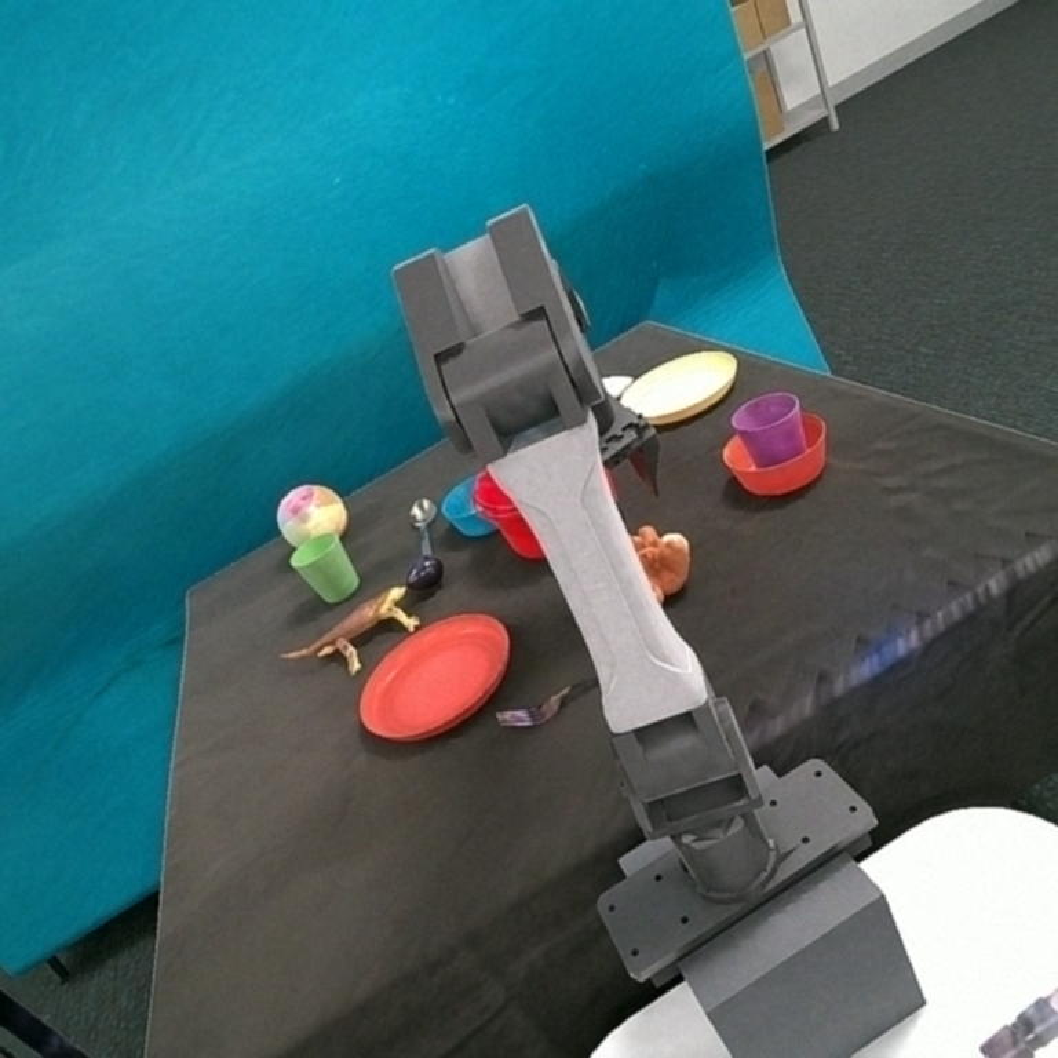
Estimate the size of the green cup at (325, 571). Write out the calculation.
True size ≈ 10.3 cm
Edge pixels: (309, 540), (340, 601)
Size in pixels = √((340 - 309)² + (601 - 540)²) = 68 px
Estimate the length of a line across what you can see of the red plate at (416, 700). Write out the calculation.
True size ≈ 18.5 cm
Edge pixels: (365, 725), (506, 631)
Size in pixels = √((506 - 365)² + (725 - 631)²) = 169 px
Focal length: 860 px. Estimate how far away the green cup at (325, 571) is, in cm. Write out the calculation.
Depth = focal length × true size / size in pixels = 860 × 10.3 / 68 = 130.3 cm
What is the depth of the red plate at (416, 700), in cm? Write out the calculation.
Depth = focal length × true size / size in pixels = 860 × 18.5 / 169 = 94.1 cm
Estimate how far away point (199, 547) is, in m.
1.511
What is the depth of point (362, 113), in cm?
130.8
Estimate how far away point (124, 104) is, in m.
1.206
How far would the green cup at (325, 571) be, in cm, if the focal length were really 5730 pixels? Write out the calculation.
Depth = focal length × true size / size in pixels = 5730 × 10.3 / 68 = 867.9 cm
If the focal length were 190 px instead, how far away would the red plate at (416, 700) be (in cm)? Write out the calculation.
Depth = focal length × true size / size in pixels = 190 × 18.5 / 169 = 20.8 cm
